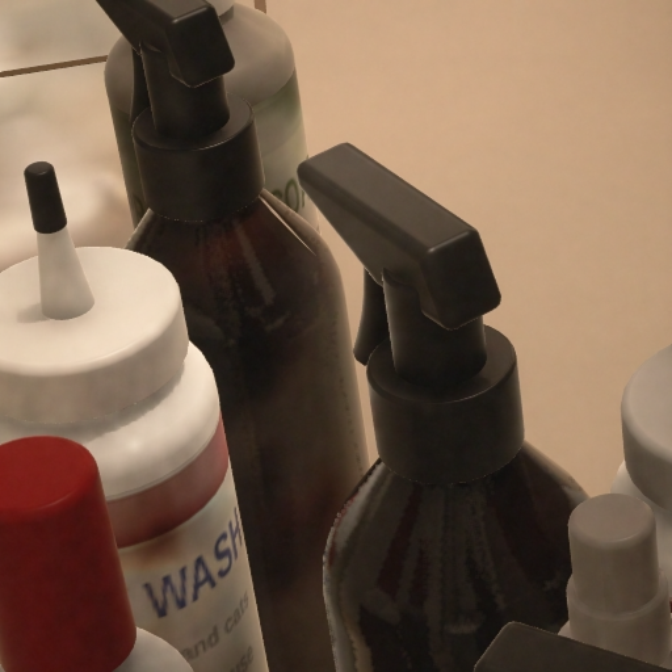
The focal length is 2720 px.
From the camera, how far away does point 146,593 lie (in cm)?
54.0

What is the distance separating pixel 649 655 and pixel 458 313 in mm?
64

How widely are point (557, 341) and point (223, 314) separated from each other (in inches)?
7.88

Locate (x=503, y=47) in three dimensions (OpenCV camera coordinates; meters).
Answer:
(0.055, -0.094, 0.892)

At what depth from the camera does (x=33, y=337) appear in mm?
522

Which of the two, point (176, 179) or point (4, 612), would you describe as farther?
point (176, 179)

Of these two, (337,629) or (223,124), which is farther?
(223,124)

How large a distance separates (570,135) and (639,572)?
16.57 inches

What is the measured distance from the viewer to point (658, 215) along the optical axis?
797mm

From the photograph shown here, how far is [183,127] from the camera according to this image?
560 mm

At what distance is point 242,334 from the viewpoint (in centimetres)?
57.0

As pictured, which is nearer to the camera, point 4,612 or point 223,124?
point 4,612

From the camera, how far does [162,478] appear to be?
0.53 metres

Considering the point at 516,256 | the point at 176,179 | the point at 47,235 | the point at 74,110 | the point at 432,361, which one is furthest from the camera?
the point at 74,110

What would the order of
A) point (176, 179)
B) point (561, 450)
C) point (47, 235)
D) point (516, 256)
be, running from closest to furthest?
point (47, 235), point (176, 179), point (561, 450), point (516, 256)

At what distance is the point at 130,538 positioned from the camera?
53.2cm

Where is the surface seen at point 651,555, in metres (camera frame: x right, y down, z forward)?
(0.050, 0.035, 0.433)

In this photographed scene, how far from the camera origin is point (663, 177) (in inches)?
32.02

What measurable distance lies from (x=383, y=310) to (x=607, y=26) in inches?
17.34

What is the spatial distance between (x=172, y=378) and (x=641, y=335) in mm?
247

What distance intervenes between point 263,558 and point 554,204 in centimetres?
24.0

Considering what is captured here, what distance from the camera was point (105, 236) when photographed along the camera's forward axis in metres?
0.82

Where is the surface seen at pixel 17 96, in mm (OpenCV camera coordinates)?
(-106, -80, 906)
